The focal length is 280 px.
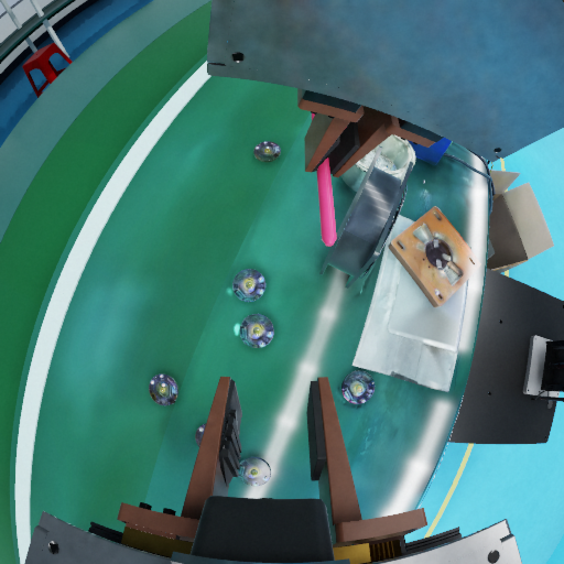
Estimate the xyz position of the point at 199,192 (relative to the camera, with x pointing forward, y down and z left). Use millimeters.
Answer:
(374, -128, 117)

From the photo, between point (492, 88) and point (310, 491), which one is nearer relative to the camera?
point (492, 88)

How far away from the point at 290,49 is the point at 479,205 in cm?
44.4

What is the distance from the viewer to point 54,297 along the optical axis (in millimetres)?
335

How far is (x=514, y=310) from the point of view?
0.593 m

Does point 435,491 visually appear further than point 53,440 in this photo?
Yes

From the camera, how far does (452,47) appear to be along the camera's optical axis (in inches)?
2.06

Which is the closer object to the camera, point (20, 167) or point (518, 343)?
point (20, 167)

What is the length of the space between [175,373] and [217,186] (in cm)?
25.9

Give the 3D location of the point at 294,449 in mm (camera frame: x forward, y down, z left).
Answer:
(289, 199, -15)

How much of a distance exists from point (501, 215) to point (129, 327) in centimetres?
122.1

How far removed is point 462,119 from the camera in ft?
0.278

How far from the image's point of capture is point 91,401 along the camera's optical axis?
302 mm

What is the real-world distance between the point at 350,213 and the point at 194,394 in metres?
0.267

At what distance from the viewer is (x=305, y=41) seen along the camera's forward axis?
6.1 centimetres

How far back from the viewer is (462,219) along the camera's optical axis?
0.360 metres

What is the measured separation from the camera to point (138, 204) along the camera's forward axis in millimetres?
373
